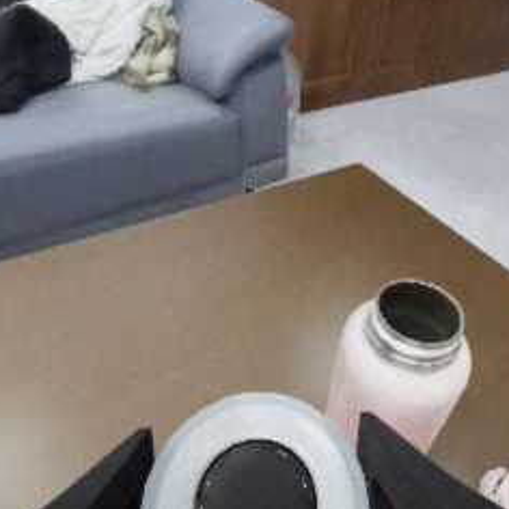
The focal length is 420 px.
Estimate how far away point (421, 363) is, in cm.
23.7
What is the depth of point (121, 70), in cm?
112.7
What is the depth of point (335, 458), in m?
0.102
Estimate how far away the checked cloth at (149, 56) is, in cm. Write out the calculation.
Physical size ~ 19.2 cm
Edge pixels: (149, 12), (149, 88)
Size in the image = 88 - 12 = 76 px
Depth = focal length * physical size / size in the image = 420 * 19.2 / 76 = 106.1 cm
